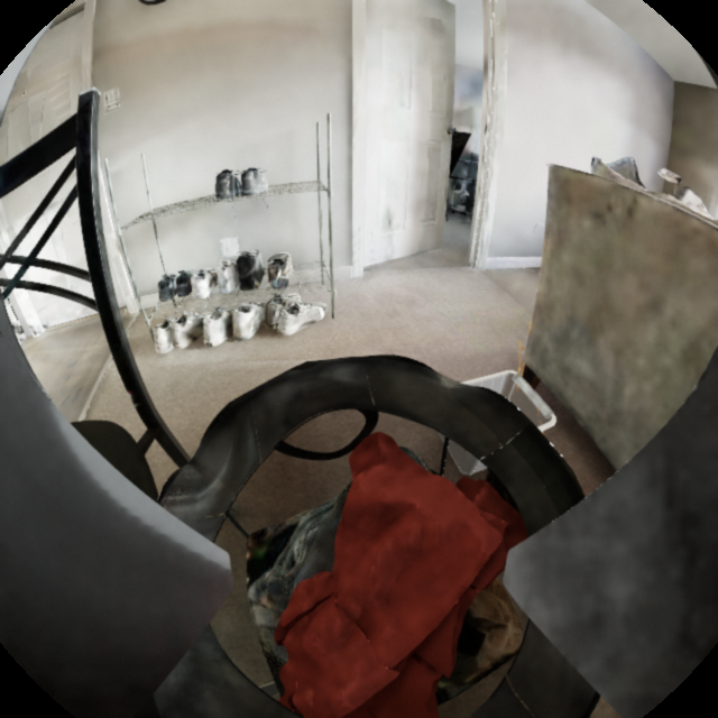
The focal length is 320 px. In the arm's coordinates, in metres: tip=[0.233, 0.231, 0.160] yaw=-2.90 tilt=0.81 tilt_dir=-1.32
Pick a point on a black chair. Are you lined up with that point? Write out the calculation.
Black chair: at (127, 449)
Going straight down, the gripper lands at: (363, 624)
Gap right in the image ≈ -0.306 m
Gap up in the image ≈ 0.162 m
Image right, in the arm's axes = (cos(yaw), sin(yaw)) = (cos(-2.90), sin(-2.90)) = (-0.971, -0.239)
Image up, in the arm's axes = (-sin(yaw), cos(yaw)) = (0.239, -0.971)
Move = gap right * image right + gap up * image up = -0.306 * (-0.971, -0.239) + 0.162 * (0.239, -0.971) = (0.336, -0.084) m
New position = tip + move = (0.233, 0.231) + (0.336, -0.084) = (0.569, 0.147) m
Distance to move = sqrt(0.336^2 + (-0.084)^2) = 0.346 m
Lined up (within 0.02 m)? 0.346 >= 0.02, so no
